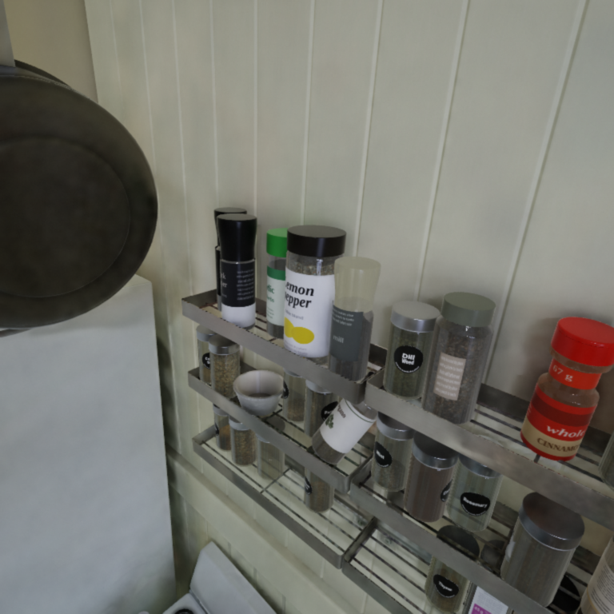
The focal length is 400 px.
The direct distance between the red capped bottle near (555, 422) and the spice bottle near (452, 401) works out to 78mm.
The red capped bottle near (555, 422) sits 321mm from the camera.
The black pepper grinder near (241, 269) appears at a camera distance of 491mm.
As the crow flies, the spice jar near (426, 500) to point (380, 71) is 423mm.
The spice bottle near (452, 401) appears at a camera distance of 355mm.
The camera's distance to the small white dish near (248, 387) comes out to 600mm.
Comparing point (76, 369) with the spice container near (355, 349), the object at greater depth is point (76, 369).
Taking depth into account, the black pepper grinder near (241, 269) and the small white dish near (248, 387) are 198mm apart.
